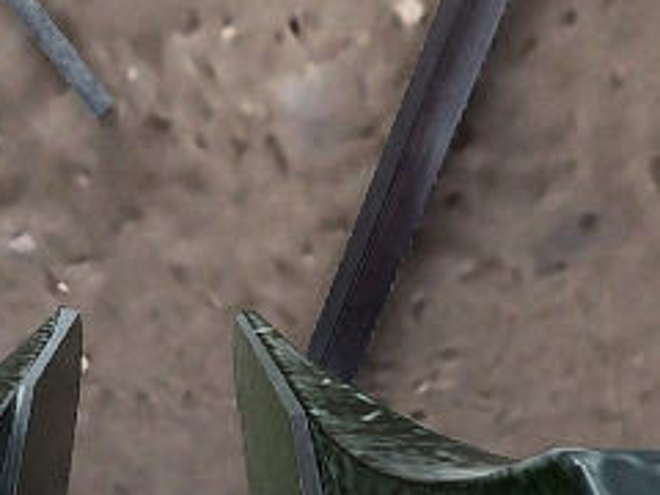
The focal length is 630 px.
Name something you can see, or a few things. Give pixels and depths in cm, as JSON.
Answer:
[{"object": "dark steel bar", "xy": [353, 312], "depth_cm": 28.8}, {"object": "thin gray metal rod", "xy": [75, 70], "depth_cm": 24.4}]

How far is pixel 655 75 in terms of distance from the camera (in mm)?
318

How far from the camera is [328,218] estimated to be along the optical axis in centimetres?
29.9

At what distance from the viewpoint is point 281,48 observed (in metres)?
0.272

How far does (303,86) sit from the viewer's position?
279mm

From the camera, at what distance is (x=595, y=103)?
1.032 feet

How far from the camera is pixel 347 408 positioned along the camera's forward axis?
0.093 metres

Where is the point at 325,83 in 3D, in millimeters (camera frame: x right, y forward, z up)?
(-6, 281, 71)

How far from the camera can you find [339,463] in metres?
0.078

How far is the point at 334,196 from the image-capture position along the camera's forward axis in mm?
296

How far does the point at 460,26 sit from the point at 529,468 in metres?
0.245

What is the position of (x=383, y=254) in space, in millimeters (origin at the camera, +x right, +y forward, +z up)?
(17, 284, -3)
